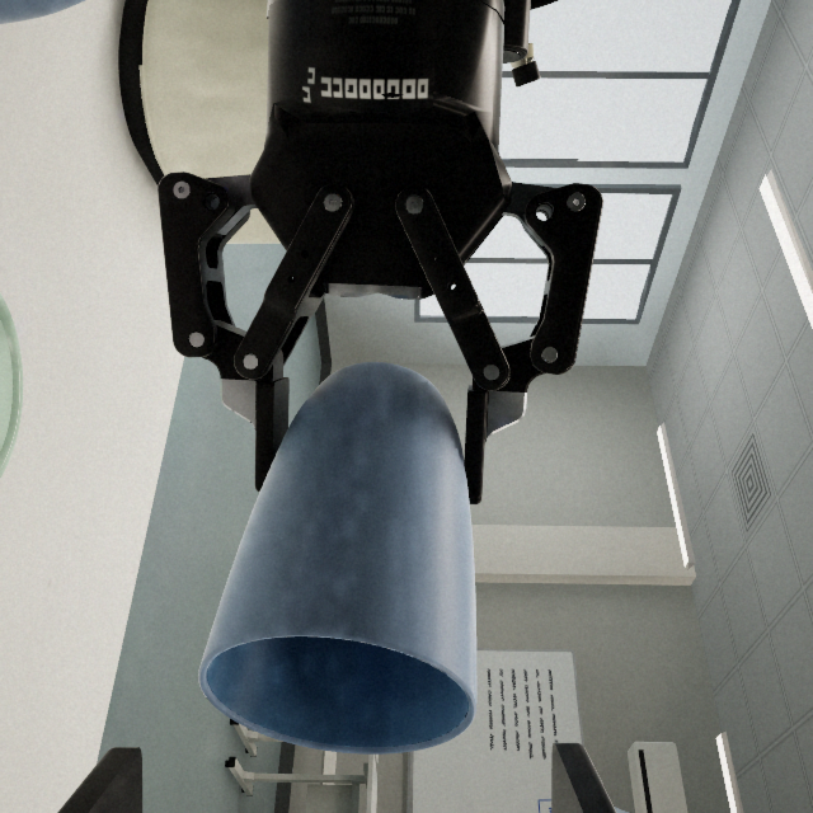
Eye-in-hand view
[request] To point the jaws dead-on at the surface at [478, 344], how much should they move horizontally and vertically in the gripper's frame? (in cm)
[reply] 3.5 cm to the right and 9.6 cm up
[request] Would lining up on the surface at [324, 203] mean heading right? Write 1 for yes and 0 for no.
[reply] 0
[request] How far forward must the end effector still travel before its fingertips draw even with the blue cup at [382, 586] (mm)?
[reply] 28 mm
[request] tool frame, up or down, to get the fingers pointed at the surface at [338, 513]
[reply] up
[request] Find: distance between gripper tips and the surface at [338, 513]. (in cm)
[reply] 6.5 cm
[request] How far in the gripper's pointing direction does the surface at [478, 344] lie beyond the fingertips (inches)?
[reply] 3.2 in
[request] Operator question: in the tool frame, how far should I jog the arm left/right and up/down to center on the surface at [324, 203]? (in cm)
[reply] 1.3 cm to the left and 14.0 cm up
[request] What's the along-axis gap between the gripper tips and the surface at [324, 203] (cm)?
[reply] 7.8 cm
